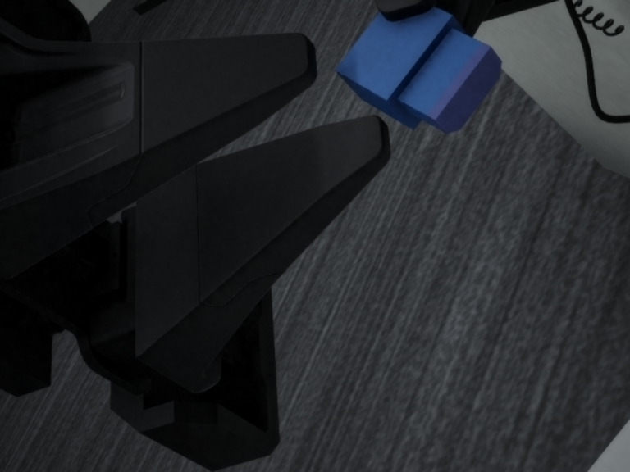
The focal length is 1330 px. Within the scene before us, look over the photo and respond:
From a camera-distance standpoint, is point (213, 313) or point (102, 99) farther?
point (213, 313)

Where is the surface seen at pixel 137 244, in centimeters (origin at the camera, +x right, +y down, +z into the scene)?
(-4.2, 0.2, 31.7)

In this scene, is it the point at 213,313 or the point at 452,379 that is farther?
the point at 452,379

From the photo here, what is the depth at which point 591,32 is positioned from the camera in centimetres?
129.5

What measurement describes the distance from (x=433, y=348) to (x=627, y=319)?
36.5cm

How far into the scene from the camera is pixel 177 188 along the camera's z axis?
0.32m

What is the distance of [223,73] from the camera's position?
0.860 feet

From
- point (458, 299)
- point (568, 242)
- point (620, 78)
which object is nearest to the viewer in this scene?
point (620, 78)

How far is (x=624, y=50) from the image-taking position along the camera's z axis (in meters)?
1.27

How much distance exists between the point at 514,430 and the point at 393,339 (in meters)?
0.39

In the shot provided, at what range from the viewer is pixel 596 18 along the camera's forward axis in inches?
43.75

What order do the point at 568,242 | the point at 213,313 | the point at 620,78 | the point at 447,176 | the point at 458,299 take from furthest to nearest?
the point at 447,176 → the point at 458,299 → the point at 568,242 → the point at 620,78 → the point at 213,313

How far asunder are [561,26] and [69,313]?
1116 mm

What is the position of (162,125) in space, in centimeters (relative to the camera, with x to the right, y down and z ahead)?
(-3.0, -2.1, 25.9)

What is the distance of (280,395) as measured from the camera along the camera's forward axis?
2.20 m

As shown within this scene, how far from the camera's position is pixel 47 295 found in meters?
0.31

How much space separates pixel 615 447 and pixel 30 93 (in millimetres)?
995

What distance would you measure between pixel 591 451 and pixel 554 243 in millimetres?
397

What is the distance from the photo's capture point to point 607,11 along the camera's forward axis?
1.20m

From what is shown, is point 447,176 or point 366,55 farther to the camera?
point 447,176

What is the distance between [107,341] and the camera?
1.029 feet

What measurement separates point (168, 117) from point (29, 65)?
3.5cm

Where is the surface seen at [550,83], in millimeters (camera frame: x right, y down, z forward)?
(288, -188, 1629)
